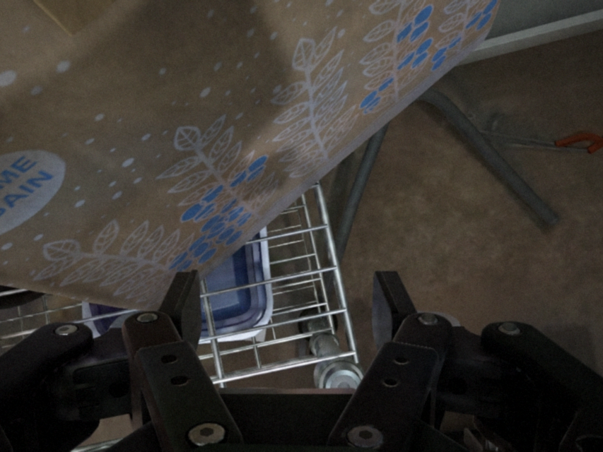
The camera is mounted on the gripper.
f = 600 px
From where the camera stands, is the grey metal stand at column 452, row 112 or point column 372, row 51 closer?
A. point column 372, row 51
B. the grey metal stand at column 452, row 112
A.
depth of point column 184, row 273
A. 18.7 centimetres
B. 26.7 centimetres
A.
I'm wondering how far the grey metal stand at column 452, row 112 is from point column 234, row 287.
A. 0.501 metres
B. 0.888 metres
B.
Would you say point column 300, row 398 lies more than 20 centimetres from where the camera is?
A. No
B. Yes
A.
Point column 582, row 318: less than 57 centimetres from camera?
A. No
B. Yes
A.
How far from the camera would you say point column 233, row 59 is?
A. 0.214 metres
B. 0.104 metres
A.
